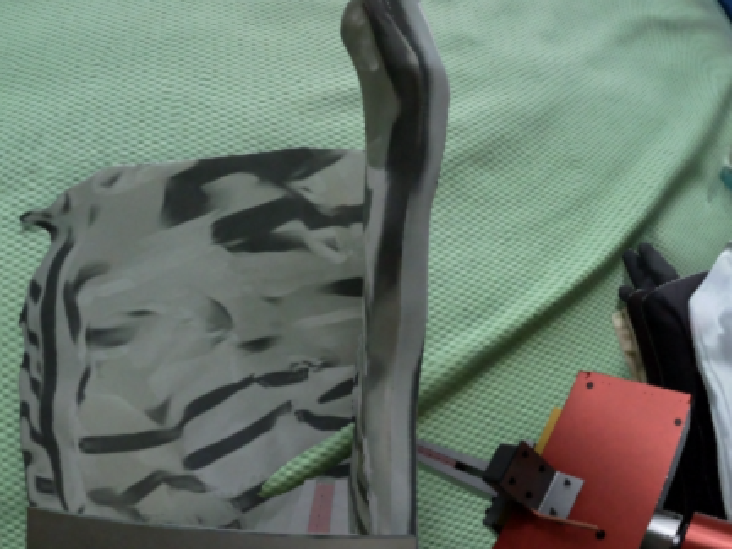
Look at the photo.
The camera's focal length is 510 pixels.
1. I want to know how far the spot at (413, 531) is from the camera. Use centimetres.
14.5 cm
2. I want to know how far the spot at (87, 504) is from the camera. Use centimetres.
25.1 cm
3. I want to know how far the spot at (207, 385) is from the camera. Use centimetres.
31.4 cm
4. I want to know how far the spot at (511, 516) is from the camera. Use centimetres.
24.8 cm
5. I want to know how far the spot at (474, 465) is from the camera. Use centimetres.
29.2 cm
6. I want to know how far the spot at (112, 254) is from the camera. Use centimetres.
31.1 cm
